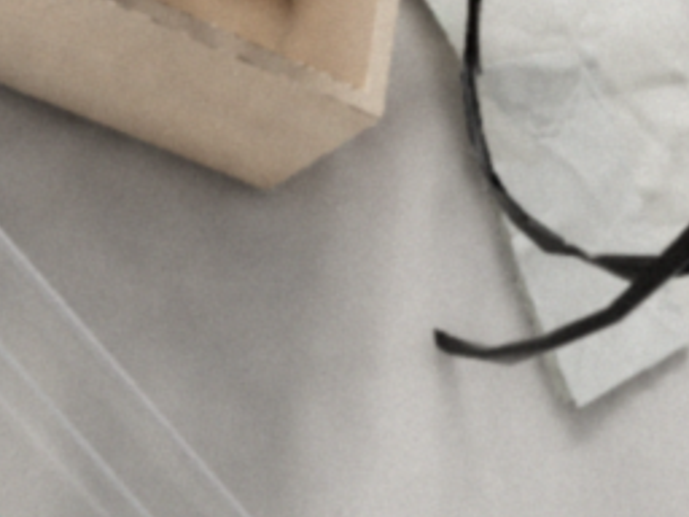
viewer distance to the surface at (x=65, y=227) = 14.8 in
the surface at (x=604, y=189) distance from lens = 19.1 in
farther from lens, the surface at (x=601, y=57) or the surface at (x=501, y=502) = the surface at (x=601, y=57)
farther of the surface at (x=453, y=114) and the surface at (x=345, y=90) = the surface at (x=453, y=114)
